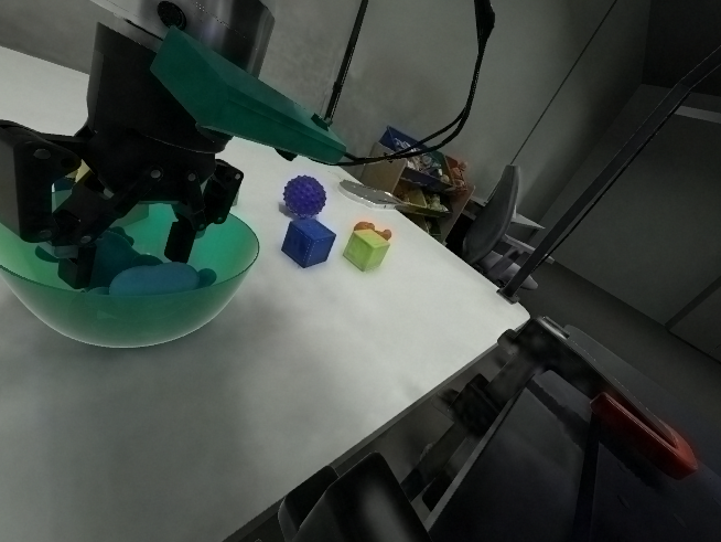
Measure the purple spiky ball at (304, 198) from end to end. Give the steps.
Physical size ≈ 8.0 cm
Endpoints: (295, 177), (313, 215)
Apparent size = √((313 − 295)² + (215 − 177)²) = 42 px
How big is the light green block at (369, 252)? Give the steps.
Physical size ≈ 7.4 cm
Endpoints: (348, 241), (383, 259)
Apparent size = √((383 − 348)² + (259 − 241)²) = 39 px
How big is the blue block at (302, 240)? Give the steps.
Physical size ≈ 7.3 cm
Endpoints: (285, 234), (329, 251)
Apparent size = √((329 − 285)² + (251 − 234)²) = 47 px
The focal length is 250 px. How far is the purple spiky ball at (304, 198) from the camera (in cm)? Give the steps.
Distance = focal length × physical size / apparent size = 250 × 8.0 / 42 = 47.6 cm
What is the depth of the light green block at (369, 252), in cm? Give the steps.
Distance = focal length × physical size / apparent size = 250 × 7.4 / 39 = 47.4 cm
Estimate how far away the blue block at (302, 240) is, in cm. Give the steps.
Distance = focal length × physical size / apparent size = 250 × 7.3 / 47 = 38.8 cm
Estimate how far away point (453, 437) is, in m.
0.239
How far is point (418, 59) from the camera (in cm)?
153.1
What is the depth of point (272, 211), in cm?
50.8
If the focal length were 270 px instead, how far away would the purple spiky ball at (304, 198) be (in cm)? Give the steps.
Distance = focal length × physical size / apparent size = 270 × 8.0 / 42 = 51.4 cm
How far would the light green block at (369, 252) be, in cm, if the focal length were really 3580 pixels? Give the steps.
Distance = focal length × physical size / apparent size = 3580 × 7.4 / 39 = 679.3 cm
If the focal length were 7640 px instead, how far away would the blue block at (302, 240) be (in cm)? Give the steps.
Distance = focal length × physical size / apparent size = 7640 × 7.3 / 47 = 1186.6 cm
